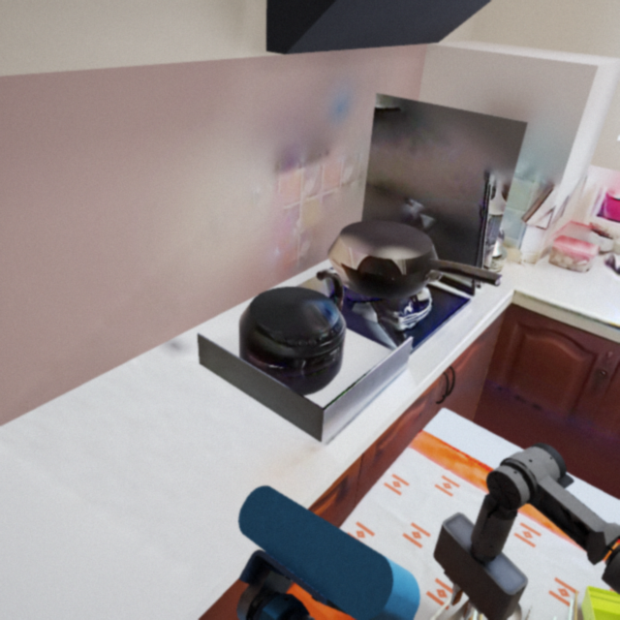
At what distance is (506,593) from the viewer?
0.74 m

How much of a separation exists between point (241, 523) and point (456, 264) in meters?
1.04

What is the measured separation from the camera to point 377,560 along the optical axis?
34.8cm

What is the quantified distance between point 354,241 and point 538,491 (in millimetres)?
869

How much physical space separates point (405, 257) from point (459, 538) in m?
0.75

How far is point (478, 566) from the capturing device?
77.4cm

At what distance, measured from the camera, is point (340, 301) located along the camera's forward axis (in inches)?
48.72

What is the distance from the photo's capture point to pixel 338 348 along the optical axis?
1178mm

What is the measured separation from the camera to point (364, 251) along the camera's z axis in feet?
4.55

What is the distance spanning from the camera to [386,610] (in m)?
0.33

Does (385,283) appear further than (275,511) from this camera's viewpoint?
Yes

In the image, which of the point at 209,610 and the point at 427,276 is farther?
the point at 427,276

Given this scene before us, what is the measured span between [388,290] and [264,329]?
0.41m

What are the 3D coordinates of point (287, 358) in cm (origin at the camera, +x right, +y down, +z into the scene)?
(-4.9, 10.5, 112.2)

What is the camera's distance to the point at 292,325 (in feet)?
3.72

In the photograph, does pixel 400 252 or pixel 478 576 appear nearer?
pixel 478 576

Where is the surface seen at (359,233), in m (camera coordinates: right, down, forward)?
(0.141, -0.214, 1.480)

